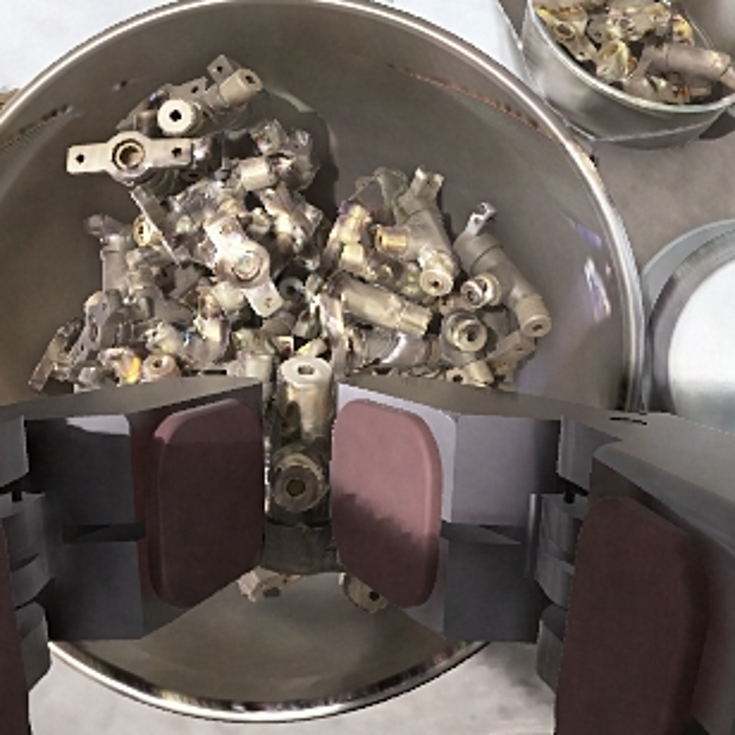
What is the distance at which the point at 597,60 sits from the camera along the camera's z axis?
0.28m

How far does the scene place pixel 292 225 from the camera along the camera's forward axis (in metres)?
0.25

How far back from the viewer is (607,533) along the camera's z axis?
0.07 meters

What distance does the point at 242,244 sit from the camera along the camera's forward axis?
22.2cm

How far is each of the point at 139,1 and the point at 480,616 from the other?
337 millimetres

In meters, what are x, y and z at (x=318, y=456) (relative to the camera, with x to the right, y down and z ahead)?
(-0.009, 0.016, 0.141)

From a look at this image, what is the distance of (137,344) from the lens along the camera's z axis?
25.1 centimetres

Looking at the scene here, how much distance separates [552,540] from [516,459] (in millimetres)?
12

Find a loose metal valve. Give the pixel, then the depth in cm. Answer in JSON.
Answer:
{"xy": [511, 289], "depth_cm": 24.7}

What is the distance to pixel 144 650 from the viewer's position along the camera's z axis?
0.672ft

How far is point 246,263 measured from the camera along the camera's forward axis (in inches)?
9.16

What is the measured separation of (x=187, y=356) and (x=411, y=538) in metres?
0.15

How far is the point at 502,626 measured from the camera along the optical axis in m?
0.10

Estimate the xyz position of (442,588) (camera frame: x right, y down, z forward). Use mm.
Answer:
(11, 31, 106)
